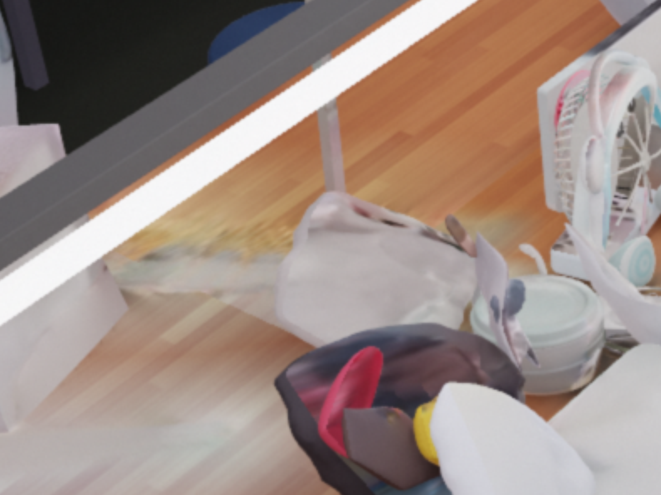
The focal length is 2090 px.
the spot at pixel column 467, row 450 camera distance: 2.1m
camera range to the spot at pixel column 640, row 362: 2.3m
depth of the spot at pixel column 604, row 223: 2.5m
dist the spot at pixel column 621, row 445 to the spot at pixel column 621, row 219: 0.5m
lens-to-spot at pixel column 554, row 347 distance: 2.4m
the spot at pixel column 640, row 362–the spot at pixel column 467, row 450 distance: 0.3m
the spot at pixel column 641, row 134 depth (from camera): 2.7m
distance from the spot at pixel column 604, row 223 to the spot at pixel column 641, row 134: 0.2m
